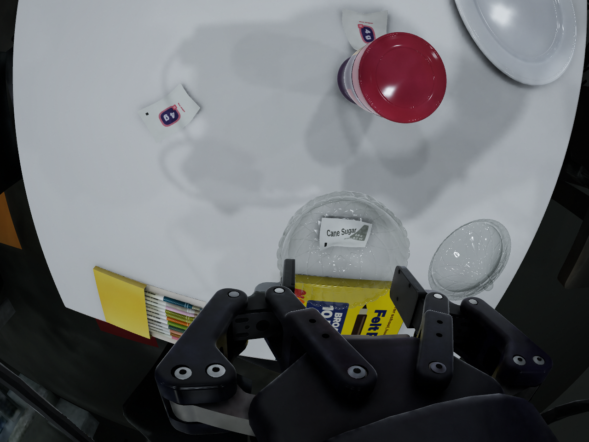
**Measure the straight-line distance from the white packet at 355,235 to point 209,185. No need to be exact. Tell me briefly.**
Roughly 0.16 metres in a straight line.

**Taking depth into account, what's the distance between point 581,261 and the yellow box at 119,290? No need to be exact. Tell me briefly.**
Looks like 0.75 metres.

**distance from camera to the white packet at 355,235? No need to be exact. Tell me briefly.**
Depth: 0.29 metres.

